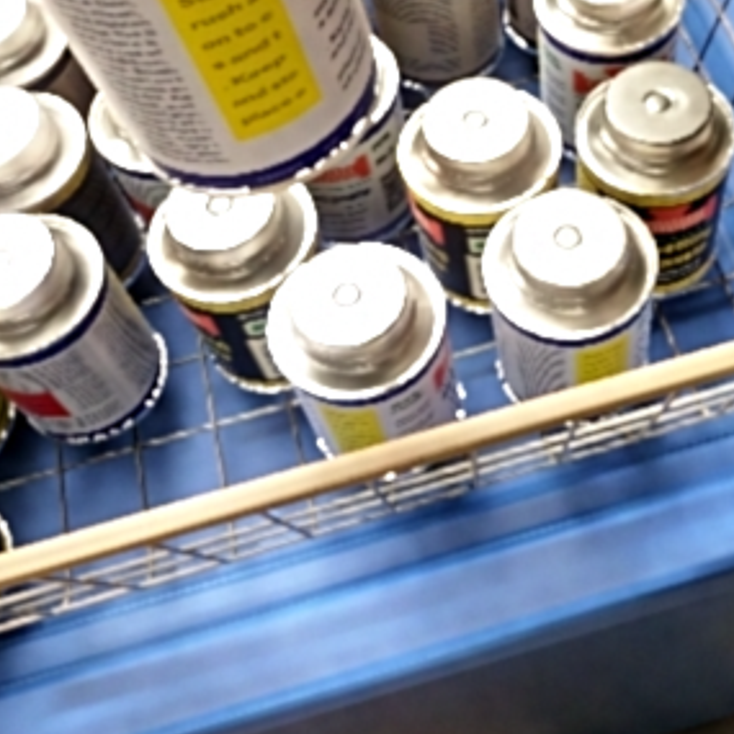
The silver lid can @ (27, 302) is at a depth of 43 cm.
Seen from the camera, the surface at (176, 658) lies at a depth of 46 cm.
From the silver lid can @ (27, 302) to the surface at (565, 230) it is 20 cm.
